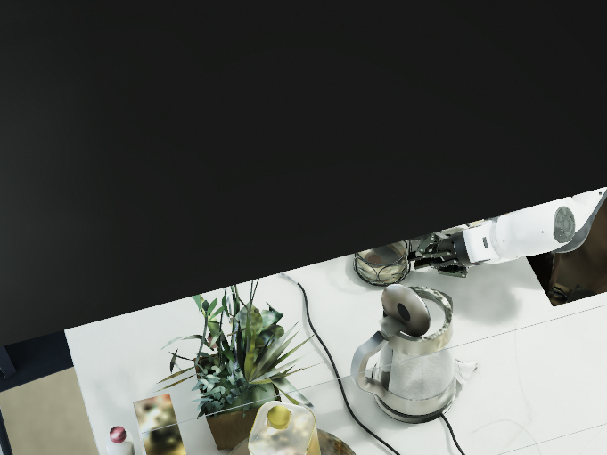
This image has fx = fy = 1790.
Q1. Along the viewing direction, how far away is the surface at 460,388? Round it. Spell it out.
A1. Three hundred forty-one centimetres

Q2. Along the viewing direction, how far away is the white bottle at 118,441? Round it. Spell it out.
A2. Three hundred twenty-two centimetres

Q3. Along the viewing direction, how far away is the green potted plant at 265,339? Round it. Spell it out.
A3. Three hundred twenty-six centimetres

